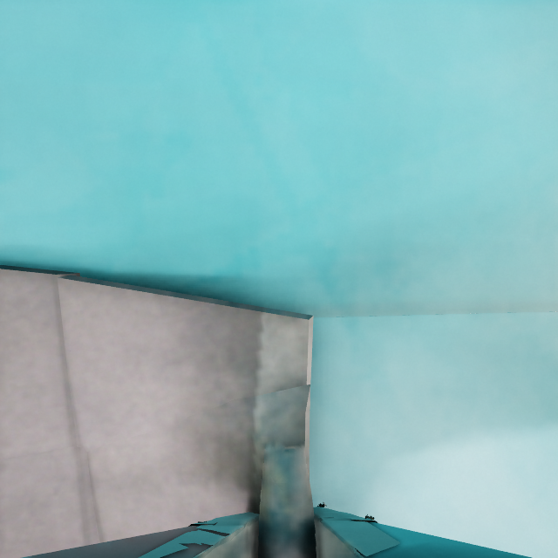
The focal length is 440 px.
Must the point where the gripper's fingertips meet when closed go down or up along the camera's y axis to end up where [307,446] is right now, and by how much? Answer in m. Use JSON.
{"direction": "up", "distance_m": 0.021}

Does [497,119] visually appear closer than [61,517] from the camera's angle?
No

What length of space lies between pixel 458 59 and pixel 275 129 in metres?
0.074

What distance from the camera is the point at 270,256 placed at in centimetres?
14.4

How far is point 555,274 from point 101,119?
167 mm

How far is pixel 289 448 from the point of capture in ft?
0.362

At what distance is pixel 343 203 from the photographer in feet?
0.491

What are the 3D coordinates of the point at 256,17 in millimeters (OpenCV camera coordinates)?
(-7, -87, 146)

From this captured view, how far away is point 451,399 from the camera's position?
154mm

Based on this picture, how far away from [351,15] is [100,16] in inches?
3.26

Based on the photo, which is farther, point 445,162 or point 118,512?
point 445,162

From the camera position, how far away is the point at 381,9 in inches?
6.08

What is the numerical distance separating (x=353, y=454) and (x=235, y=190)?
9.6 centimetres

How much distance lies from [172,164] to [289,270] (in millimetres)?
51

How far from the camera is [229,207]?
143 millimetres

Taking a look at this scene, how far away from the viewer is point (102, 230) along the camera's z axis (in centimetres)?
13.5

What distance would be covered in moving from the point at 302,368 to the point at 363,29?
0.118 metres

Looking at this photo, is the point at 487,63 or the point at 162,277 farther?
the point at 487,63

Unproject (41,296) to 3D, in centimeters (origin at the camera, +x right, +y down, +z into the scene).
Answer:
(-6.8, 0.5, 12.7)

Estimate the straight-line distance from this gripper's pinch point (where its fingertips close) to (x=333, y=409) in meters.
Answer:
0.042

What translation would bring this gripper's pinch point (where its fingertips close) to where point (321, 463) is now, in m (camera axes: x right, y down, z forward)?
(0.012, -0.003, 0.031)

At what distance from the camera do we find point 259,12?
0.147 meters

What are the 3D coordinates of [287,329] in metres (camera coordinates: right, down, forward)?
(0.002, 0.014, 0.121)

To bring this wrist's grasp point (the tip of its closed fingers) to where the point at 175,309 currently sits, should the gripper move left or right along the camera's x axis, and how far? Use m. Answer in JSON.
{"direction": "left", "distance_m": 0.031}

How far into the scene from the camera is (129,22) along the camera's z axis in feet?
0.455
